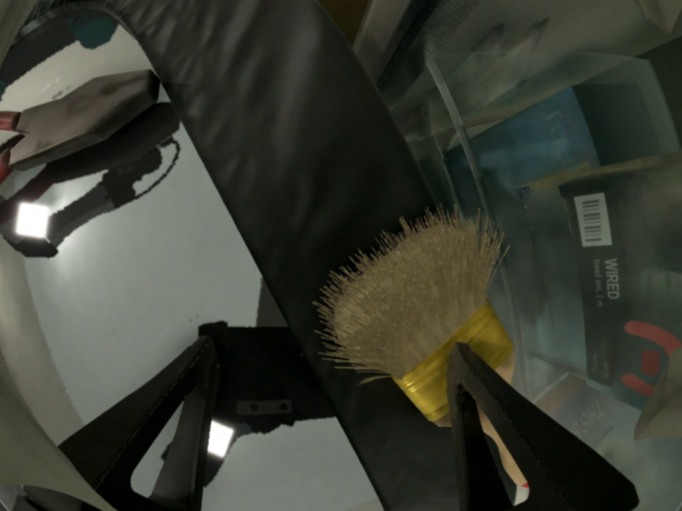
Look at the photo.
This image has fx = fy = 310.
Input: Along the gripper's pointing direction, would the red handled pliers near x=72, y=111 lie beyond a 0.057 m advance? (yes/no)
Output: No.
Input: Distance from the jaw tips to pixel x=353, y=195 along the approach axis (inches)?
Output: 1.5 in ahead.
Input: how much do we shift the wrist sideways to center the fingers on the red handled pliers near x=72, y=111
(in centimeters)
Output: Roughly 10.1 cm to the left.
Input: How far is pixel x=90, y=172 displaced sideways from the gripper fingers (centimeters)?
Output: 10.4 cm to the left, more or less.
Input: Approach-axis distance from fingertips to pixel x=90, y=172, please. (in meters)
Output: Approx. 0.036 m.
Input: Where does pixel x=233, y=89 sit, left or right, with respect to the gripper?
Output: That's left.
